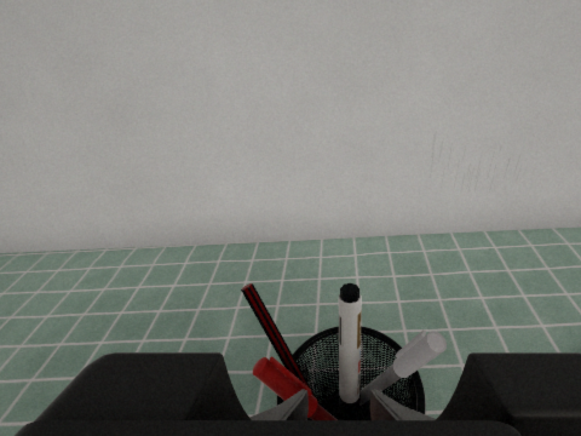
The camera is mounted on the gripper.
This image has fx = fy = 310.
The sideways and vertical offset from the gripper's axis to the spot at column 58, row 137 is 33 cm to the left and 9 cm up.
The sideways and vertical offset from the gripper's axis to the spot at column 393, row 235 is 8 cm to the right and 5 cm down.
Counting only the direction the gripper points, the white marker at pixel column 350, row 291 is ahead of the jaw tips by 6 cm.
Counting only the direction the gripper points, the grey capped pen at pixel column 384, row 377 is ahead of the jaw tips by 5 cm.
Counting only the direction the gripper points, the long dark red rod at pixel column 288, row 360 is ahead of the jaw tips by 4 cm.
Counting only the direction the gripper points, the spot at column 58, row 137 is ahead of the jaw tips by 27 cm.
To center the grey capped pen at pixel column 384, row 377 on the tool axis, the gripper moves 3 cm to the right and 4 cm down.
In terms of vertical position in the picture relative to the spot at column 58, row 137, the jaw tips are further down.
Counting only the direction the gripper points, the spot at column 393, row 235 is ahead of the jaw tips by 30 cm.
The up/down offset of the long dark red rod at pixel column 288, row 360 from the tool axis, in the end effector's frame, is 2 cm down.
